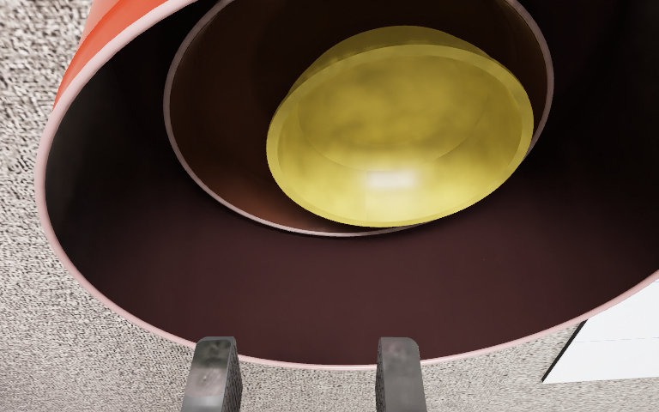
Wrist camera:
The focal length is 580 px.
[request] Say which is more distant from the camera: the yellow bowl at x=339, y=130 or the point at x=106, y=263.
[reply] yellow bowl at x=339, y=130
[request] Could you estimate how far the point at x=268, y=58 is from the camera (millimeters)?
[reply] 234
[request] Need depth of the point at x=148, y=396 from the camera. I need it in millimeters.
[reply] 560
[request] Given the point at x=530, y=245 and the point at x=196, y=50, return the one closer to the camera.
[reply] point at x=196, y=50
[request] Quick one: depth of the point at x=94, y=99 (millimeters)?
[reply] 214
